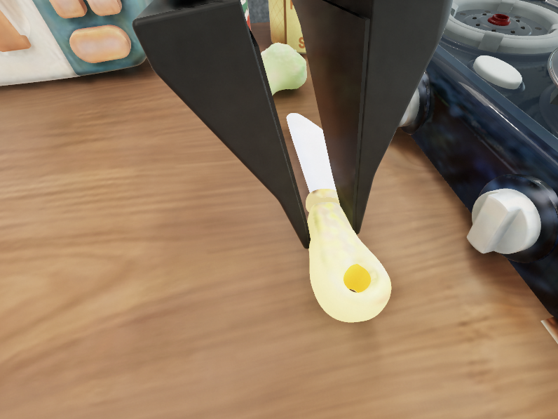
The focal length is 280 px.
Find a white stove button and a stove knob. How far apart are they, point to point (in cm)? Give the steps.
White stove button: pixel (497, 71), depth ≈ 13.9 cm
Stove knob: pixel (520, 224), depth ≈ 10.7 cm
Gap in the image plane ≈ 7.8 cm
Depth gap = 13.9 - 10.7 = 3.2 cm
Total distance = √(gap in the image plane² + depth gap²) = √(7.8² + 3.2²) = 8.4 cm
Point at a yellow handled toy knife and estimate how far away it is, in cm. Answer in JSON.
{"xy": [359, 274], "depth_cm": 9.6}
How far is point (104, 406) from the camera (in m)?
0.093
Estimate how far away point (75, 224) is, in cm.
13.6
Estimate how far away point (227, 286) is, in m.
0.118
